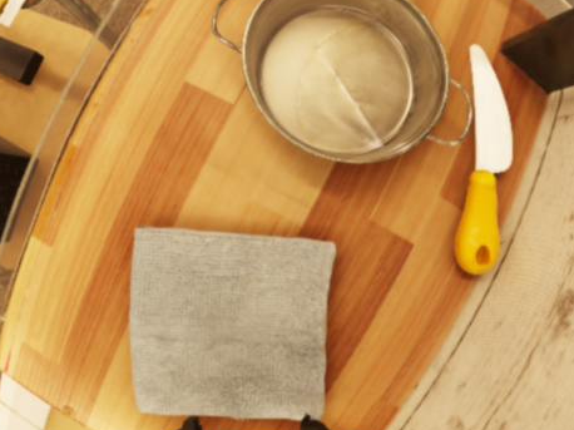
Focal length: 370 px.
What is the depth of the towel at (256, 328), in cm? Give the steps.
Physical span ~ 10.1 cm
Edge pixels: (129, 318), (326, 334)
Span in the image = sqrt((326 - 129)**2 + (334 - 318)**2) = 198 px
Depth = focal length * physical span / span in the image = 370 * 10.1 / 198 = 18.9 cm
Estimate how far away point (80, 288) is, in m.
0.191
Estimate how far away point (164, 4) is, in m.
0.178
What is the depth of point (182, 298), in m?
0.177
